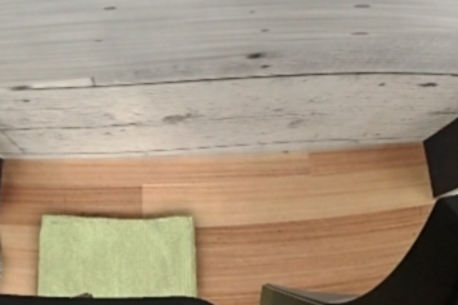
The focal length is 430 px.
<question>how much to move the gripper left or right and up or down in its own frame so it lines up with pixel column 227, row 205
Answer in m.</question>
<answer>The alignment correction needed for pixel column 227, row 205 in gripper coordinates is 0.040 m right and 0.055 m down.</answer>
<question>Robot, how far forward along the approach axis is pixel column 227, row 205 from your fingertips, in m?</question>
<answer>Depth-wise, along the approach, pixel column 227, row 205 lies in front of the fingers by 0.130 m.</answer>
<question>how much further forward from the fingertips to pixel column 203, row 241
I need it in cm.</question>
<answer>Moving straight along its axis, the tool tip reaches the level of pixel column 203, row 241 after 11.2 cm.</answer>
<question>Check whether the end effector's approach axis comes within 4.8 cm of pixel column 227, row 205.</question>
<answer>No</answer>
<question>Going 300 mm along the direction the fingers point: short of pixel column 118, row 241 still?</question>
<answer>No</answer>
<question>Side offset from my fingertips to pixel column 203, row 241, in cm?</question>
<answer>To line the gripper up with pixel column 203, row 241, it needs to move 2.3 cm right.</answer>
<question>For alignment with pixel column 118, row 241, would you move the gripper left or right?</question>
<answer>To line up with pixel column 118, row 241, the gripper must shift left.</answer>
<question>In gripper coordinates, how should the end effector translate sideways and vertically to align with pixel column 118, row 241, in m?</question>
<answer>The sideways and vertical offset from the gripper's axis to pixel column 118, row 241 is 0.034 m left and 0.067 m down.</answer>
